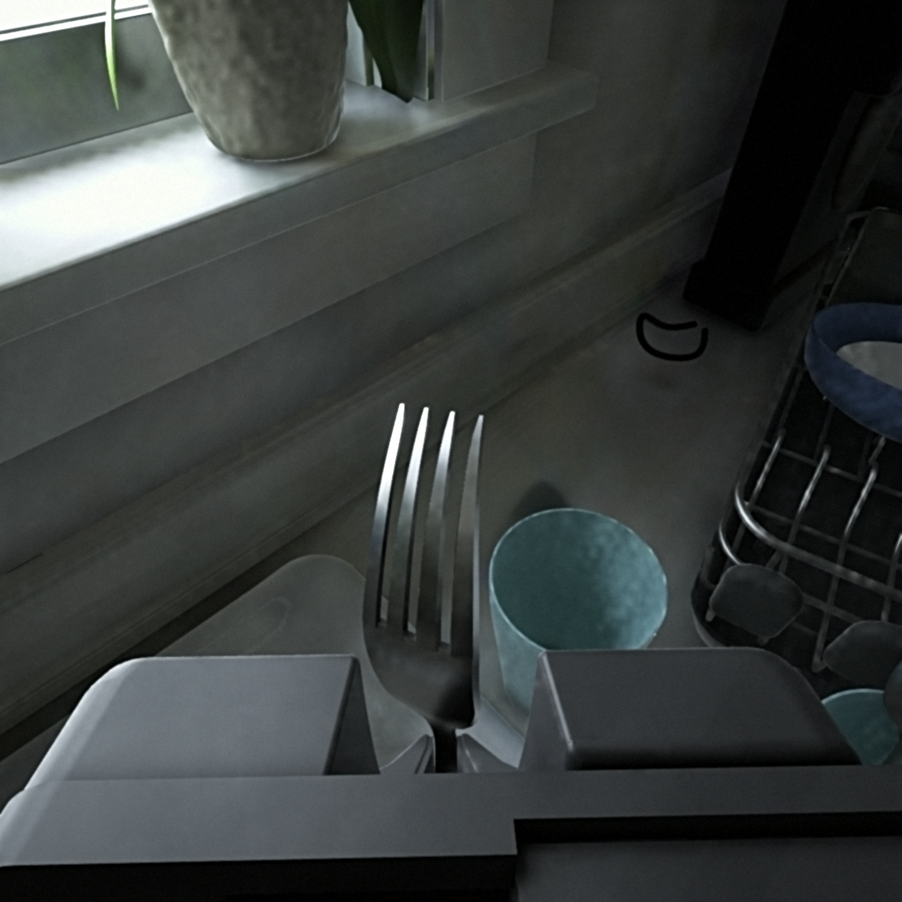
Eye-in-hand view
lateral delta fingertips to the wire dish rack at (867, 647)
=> 20.0 centimeters right
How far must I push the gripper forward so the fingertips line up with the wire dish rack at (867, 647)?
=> about 12.3 centimeters
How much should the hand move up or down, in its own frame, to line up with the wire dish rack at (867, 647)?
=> 8.6 centimeters down
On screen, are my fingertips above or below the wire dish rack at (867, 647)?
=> below
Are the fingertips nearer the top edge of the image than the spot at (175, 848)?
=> yes
